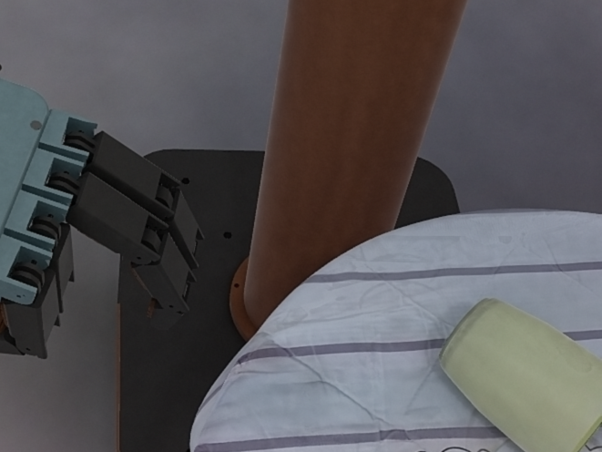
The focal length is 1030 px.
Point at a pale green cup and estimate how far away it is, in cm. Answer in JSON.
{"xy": [478, 355], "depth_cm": 68.1}
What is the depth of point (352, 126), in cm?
94.1
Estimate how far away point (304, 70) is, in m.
0.925
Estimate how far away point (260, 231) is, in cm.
115.1
